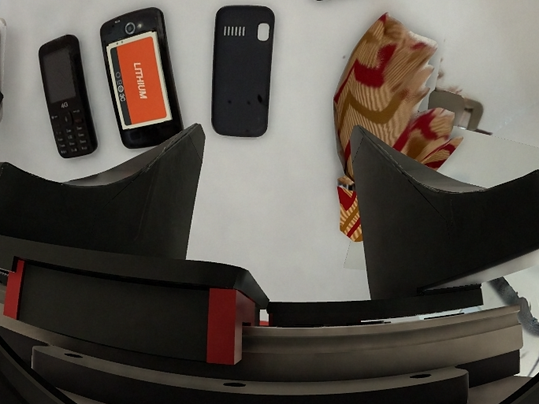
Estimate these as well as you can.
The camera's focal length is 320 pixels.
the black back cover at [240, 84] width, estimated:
0.053 m.
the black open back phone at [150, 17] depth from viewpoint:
0.249 m.
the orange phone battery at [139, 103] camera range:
0.276 m.
